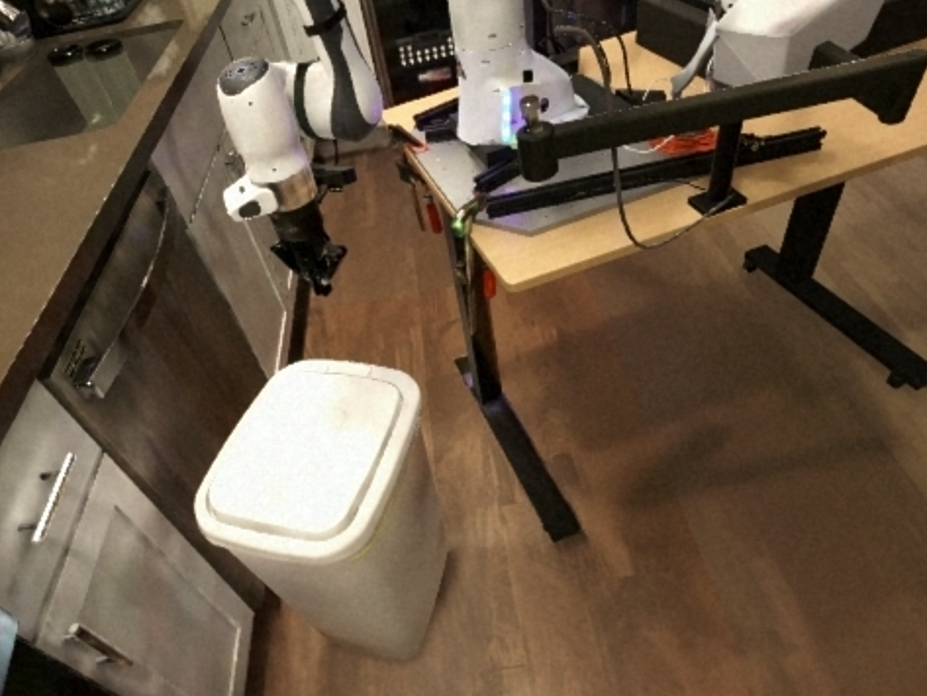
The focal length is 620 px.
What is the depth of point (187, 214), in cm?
136.0
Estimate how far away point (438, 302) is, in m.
2.176
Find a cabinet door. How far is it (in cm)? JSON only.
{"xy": [257, 302], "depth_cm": 174.2}
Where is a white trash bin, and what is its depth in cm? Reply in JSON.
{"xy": [322, 510], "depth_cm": 93.6}
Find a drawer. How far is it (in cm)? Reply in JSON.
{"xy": [44, 440], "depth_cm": 80.0}
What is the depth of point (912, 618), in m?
1.259
